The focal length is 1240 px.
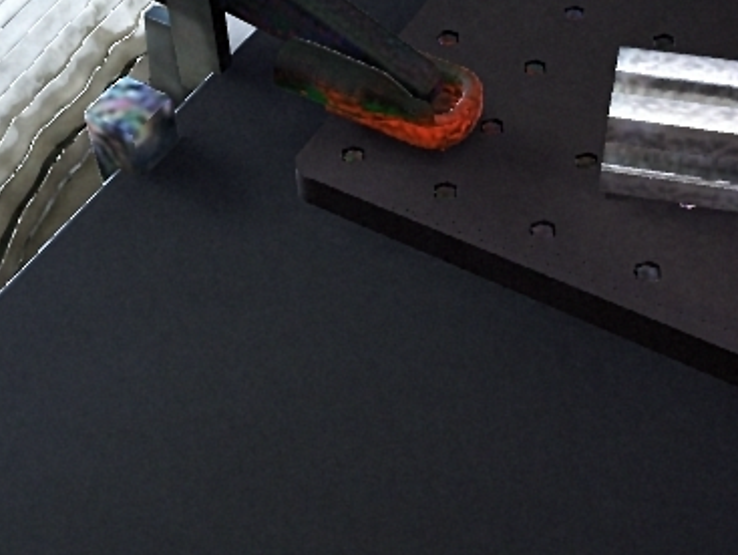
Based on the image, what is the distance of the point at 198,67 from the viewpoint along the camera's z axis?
0.344 meters

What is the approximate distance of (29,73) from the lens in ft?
2.102

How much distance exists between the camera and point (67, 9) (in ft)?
2.241

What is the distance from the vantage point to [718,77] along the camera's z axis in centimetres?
27.9

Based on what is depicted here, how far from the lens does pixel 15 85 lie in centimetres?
63.2

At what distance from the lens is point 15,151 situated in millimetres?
610

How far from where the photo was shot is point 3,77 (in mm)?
634

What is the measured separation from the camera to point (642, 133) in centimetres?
27.5

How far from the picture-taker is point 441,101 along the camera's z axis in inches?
12.07
